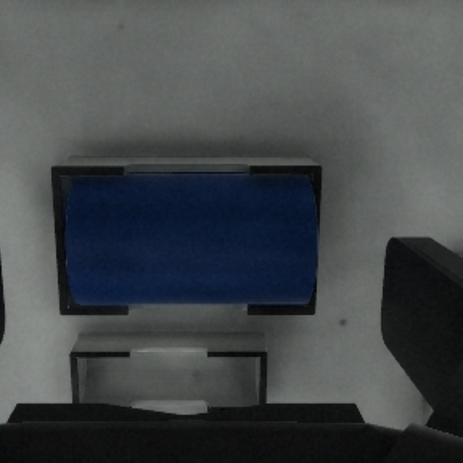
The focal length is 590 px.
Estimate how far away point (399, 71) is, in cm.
15.7
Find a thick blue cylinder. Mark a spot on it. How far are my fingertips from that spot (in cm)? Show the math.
Where the fingertips would meet: pixel (192, 281), depth ≈ 12.0 cm
Thick blue cylinder: pixel (274, 251), depth ≈ 13.5 cm
Ahead = object depth - fingertip depth = 13.5 - 12.0 = 1.5 cm
Right of the fingertips ≈ 1.8 cm
Down from the fingertips ≈ -0.6 cm
Distance = √(ahead² + right² + down²) = √(1.5² + 1.8² + (-0.6)²) = 2.4 cm
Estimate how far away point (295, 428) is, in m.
0.05
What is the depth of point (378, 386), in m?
0.18
